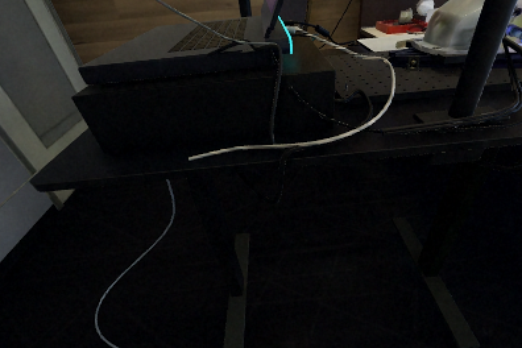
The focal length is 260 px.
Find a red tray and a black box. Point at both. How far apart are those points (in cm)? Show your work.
Red tray: pixel (385, 28), depth: about 170.1 cm
Black box: pixel (211, 120), depth: about 38.5 cm
Difference in the image plane: about 120.2 cm
Depth difference = 170.1 - 38.5 = 131.6 cm
Total distance = sqrt(difference in the image plane^2 + depth difference^2) = sqrt(120.2^2 + 131.6^2) = 178.2 cm
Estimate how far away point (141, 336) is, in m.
1.059
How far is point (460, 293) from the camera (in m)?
1.104
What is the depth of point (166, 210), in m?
1.654
